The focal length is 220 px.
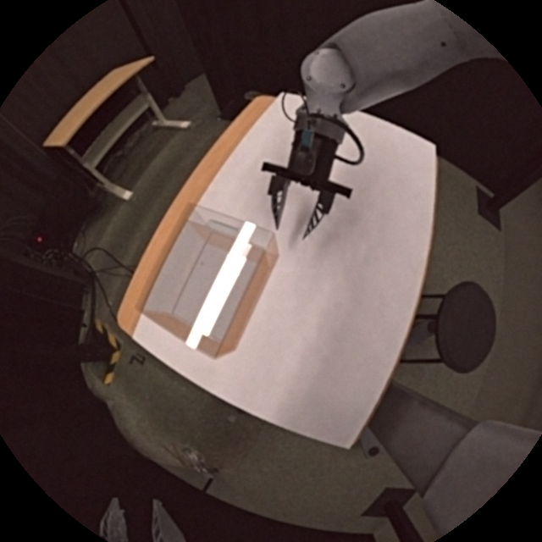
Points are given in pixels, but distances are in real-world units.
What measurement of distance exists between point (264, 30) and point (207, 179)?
1.424 meters

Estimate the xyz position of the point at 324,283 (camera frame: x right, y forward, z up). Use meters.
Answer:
(0.097, 0.384, -0.022)

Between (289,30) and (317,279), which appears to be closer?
(317,279)

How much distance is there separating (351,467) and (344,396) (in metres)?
1.036

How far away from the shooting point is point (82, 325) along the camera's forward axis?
1095 mm

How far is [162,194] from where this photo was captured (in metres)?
1.315

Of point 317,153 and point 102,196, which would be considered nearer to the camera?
point 317,153

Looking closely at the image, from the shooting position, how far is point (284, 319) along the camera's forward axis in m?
0.376

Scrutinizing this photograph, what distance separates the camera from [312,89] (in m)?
0.209

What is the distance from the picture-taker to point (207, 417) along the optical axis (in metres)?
0.955

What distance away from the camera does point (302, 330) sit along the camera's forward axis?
0.369 meters

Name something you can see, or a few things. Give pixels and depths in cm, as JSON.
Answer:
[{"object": "clear plastic box", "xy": [219, 306], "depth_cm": 28.0}]

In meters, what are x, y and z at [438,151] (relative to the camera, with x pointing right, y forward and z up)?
(1.244, 1.109, 0.891)

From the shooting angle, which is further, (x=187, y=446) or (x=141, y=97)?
(x=141, y=97)

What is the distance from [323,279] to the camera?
38.6cm

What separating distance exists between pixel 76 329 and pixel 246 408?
58.49 inches

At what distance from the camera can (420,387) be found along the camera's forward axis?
2.879 feet

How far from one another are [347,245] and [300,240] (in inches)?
3.62
